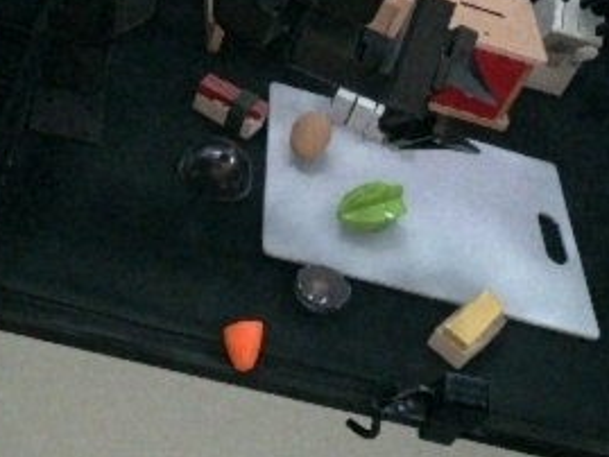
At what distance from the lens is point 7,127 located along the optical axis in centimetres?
96.4

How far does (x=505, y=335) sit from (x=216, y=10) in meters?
0.42

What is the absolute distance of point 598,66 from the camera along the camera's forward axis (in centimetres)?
149.3

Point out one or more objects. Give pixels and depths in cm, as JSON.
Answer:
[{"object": "small gray bowl", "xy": [327, 297], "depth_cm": 96.8}, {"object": "orange carrot", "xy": [236, 338], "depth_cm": 86.7}, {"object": "shiny dark bowl", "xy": [225, 168], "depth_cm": 100.3}, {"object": "light green toy vegetable", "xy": [367, 209], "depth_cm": 102.3}, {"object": "yellow block", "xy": [478, 317], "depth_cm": 97.6}]

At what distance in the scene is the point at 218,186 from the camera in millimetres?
1004

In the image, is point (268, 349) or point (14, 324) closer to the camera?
point (14, 324)

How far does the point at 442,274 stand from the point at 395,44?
0.855 feet

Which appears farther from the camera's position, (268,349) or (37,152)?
(37,152)

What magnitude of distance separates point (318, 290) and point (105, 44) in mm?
325

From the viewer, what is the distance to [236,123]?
108.4cm

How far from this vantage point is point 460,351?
955 mm

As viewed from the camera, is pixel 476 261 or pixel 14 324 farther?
pixel 476 261

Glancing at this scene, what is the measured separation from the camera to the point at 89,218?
938 millimetres

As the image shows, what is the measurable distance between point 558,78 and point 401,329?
0.54 meters

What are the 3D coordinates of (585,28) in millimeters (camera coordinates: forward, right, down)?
(1305, 346, -248)

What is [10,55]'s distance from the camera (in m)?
1.06

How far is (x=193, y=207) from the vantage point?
997mm

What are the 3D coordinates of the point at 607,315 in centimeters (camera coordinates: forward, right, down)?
(110.3, 31.5, 9.1)
